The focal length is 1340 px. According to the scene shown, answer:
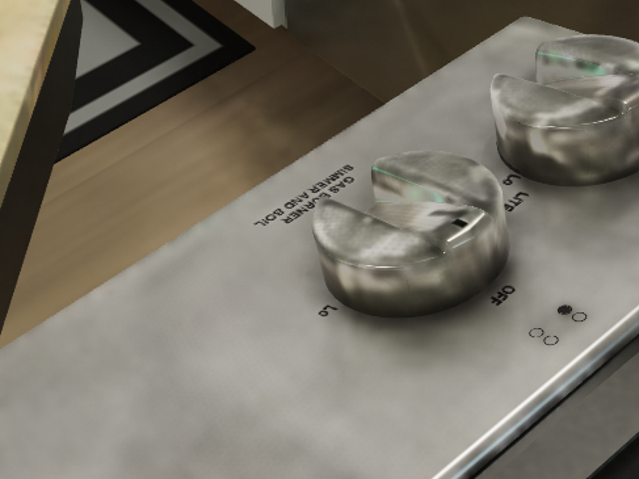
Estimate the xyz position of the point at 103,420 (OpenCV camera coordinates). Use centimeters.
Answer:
(-5.4, 4.5, 33.9)

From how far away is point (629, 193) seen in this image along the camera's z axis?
1.214ft

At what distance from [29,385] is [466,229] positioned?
122 mm

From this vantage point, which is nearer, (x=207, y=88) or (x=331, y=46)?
(x=331, y=46)

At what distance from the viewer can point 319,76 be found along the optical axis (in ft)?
5.908

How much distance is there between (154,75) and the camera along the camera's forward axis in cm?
180.0

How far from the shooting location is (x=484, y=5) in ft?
4.403

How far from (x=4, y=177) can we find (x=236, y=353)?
37.0 cm

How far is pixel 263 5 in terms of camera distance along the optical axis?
1662mm

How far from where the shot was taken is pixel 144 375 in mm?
350

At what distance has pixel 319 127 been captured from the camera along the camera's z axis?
173.3 centimetres

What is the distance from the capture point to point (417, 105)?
43.1cm

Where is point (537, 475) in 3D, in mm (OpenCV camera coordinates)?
(46, 50, 280)

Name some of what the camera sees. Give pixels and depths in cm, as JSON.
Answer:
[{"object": "range knob", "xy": [606, 103], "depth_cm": 36.9}]

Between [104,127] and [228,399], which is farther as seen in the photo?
[104,127]

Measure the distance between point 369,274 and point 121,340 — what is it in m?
0.072

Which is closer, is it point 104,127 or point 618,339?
point 618,339

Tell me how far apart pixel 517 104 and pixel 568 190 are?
2.9cm
